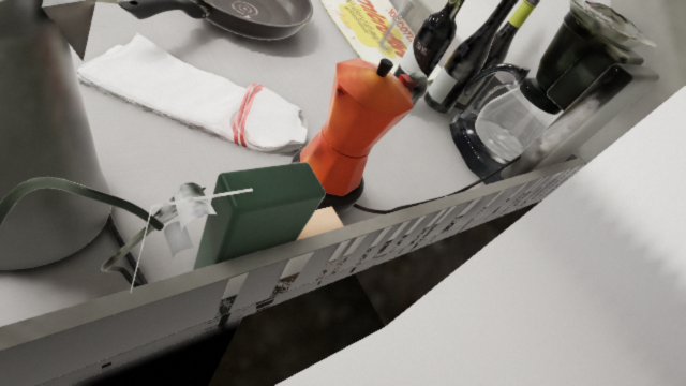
<question>I'm wondering how far the white towel at (245, 125) is from the orange moka pot at (359, 114).</question>
<answer>Roughly 26.1 cm</answer>
<question>I'm wondering how far the glass coffee carafe at (518, 106) is from the wine bottle at (474, 53).</question>
<answer>Roughly 16.3 cm</answer>
<question>I'm wondering how far the surface at (296, 139) is from the surface at (524, 62).</question>
<answer>Roughly 64.2 cm</answer>
<question>I'm wondering how far the surface at (428, 39) is from the surface at (74, 101).</question>
<answer>Roughly 64.6 cm</answer>
<question>I'm wondering how far the surface at (243, 69) is from the surface at (537, 27).</question>
<answer>Roughly 69.5 cm</answer>
<question>Checking: how far is the wine bottle at (474, 53) from my camera right now?</question>
<answer>Roughly 85.4 cm</answer>
<question>Determine whether the glass coffee carafe at (518, 106) is located at a distance greater than 60 cm from the camera. Reply YES or NO.</question>
<answer>YES</answer>
